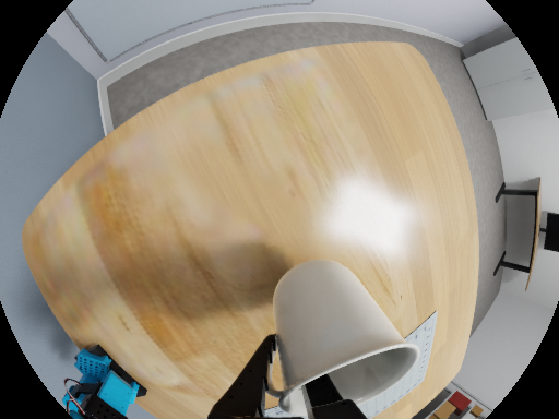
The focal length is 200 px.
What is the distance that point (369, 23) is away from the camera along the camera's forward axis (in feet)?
3.352

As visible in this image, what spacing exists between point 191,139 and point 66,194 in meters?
0.171

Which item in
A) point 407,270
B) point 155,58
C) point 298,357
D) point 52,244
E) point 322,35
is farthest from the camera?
point 322,35

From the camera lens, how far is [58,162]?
1.083 ft

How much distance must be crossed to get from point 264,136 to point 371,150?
12.6 centimetres

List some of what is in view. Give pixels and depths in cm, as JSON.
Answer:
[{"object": "white mug", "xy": [312, 339], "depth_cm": 8.3}]

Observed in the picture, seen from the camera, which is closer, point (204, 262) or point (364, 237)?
point (204, 262)

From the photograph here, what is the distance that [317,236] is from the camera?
20.5cm

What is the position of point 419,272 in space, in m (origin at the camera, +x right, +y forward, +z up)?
(0.217, 0.251, -0.097)

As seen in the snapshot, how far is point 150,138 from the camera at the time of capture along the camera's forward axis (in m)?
0.161

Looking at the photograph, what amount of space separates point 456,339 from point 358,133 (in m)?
0.650

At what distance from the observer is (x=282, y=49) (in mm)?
910

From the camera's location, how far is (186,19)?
591mm

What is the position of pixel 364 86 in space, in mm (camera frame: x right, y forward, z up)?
(108, 209, 156)

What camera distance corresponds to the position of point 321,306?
101 millimetres

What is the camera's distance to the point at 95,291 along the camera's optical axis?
0.497ft

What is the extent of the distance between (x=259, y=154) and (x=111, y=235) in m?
0.174

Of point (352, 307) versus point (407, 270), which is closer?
point (352, 307)
